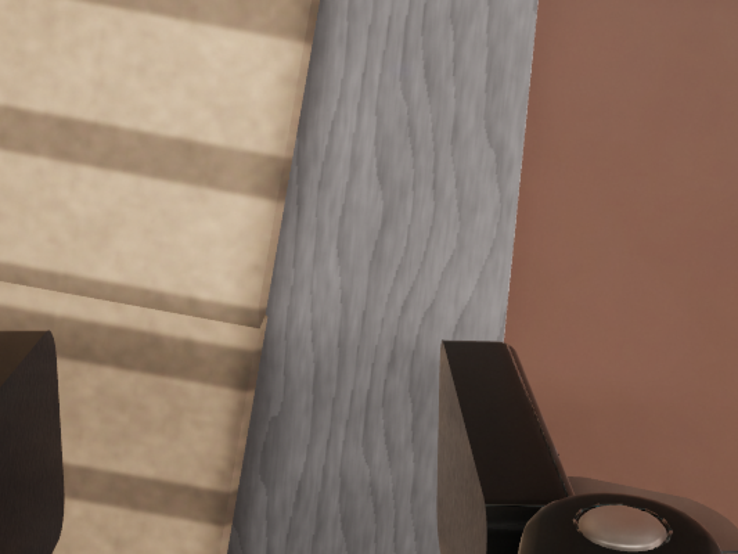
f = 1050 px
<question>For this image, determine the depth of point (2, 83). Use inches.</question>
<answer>About 6.7 inches</answer>
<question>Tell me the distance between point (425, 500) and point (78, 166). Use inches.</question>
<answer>About 3.3 inches</answer>
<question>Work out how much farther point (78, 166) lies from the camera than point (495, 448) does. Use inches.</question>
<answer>About 3.7 inches</answer>
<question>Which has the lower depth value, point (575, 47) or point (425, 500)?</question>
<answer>Point (425, 500)</answer>
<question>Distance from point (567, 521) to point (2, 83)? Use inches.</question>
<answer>About 5.4 inches</answer>
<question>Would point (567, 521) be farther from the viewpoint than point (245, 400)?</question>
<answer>No</answer>
